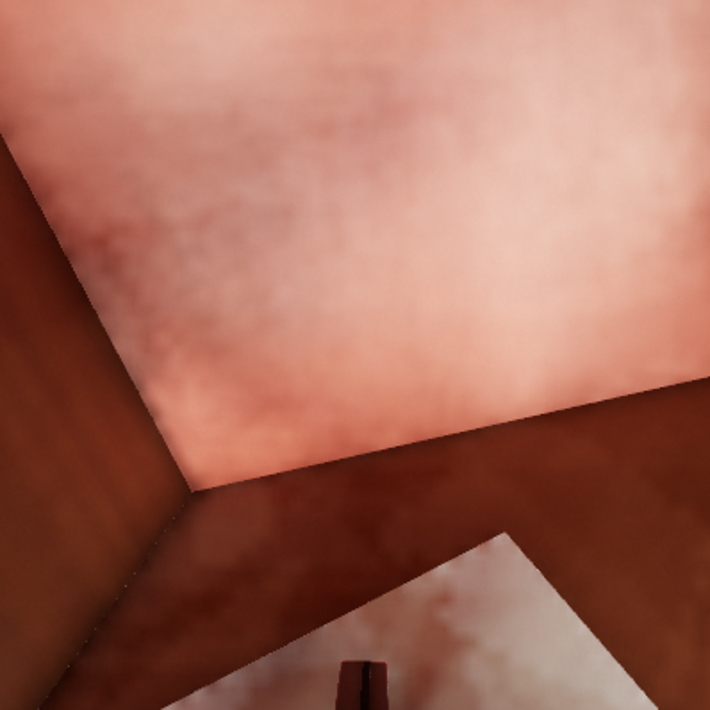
Image up/down needed from the gripper's centerline for the surface at [298, 82]:
Up
forward end effector travel left to the surface at [107, 536]:
9.8 cm
the surface at [452, 243] L/R of the gripper:
Right
the surface at [107, 536] lateral side relative to the gripper:
Left
gripper approach distance the surface at [452, 243]:
8.5 cm
